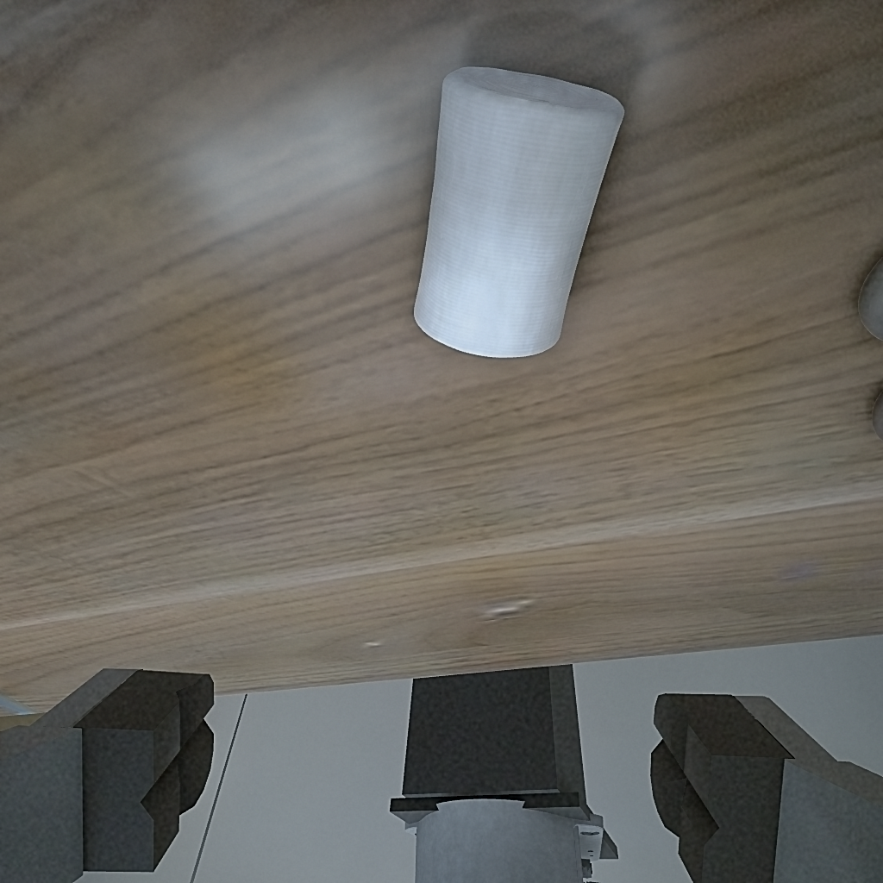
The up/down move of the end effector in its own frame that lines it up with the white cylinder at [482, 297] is 70 mm up.
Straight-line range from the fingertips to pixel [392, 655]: 238 mm.
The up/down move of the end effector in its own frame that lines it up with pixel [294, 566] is 26 mm down.
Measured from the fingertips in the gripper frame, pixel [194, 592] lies 119 mm left, 45 mm down and 186 mm forward.
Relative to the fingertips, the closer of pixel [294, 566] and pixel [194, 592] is pixel [294, 566].
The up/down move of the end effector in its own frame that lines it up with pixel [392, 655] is 91 mm down.
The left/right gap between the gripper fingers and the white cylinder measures 10 mm right.
